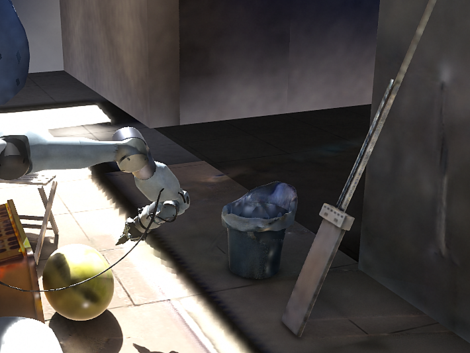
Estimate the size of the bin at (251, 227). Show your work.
True span ≈ 38.7 cm
Edges: (246, 277), (264, 185)
Apparent span = sqrt((264 - 246)^2 + (277 - 185)^2) = 94 px
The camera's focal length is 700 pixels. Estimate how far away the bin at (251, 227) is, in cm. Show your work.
Depth = focal length * true span / apparent span = 700 * 38.7 / 94 = 288.2 cm
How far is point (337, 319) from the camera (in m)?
2.425
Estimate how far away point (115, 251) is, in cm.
301.9
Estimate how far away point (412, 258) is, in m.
2.472
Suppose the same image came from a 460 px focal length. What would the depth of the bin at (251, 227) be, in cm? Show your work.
Depth = focal length * true span / apparent span = 460 * 38.7 / 94 = 189.4 cm
